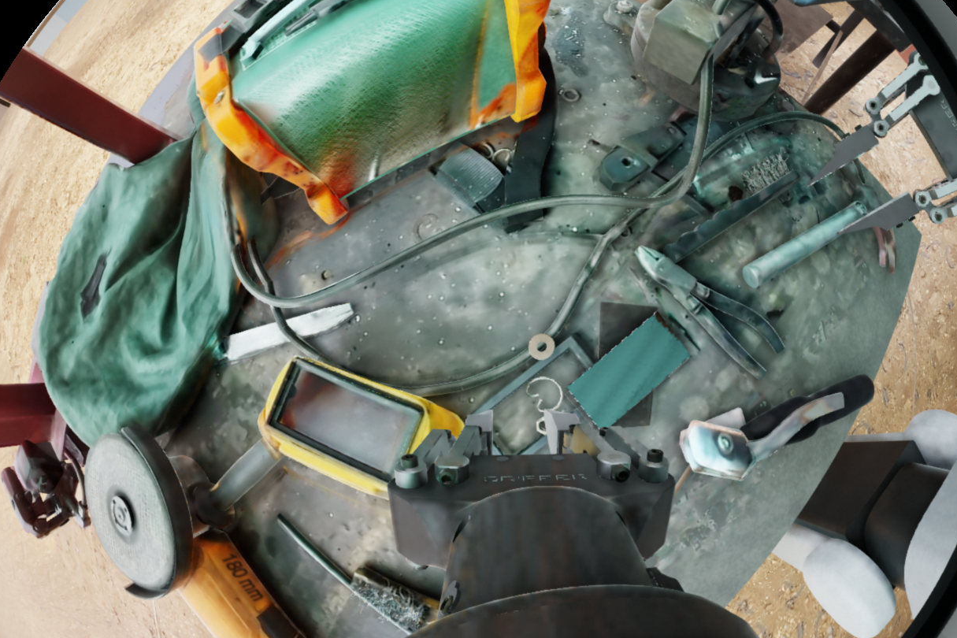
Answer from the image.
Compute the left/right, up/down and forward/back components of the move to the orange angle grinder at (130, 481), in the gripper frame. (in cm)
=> Move the gripper 38 centimetres to the left, 9 centimetres down and 2 centimetres forward.
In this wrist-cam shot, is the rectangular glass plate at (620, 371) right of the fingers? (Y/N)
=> Y
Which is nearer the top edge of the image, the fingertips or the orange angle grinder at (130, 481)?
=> The fingertips are nearer the top of the image than the orange angle grinder at (130, 481).
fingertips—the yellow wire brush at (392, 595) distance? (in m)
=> I estimate 0.26 metres.
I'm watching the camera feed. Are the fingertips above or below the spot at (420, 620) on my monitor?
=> The fingertips appear above the spot at (420, 620) in the picture.
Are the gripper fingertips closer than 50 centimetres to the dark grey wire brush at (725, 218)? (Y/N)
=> Y
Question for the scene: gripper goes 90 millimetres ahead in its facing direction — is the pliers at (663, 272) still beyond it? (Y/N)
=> Y
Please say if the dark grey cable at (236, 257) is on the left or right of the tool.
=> Left!
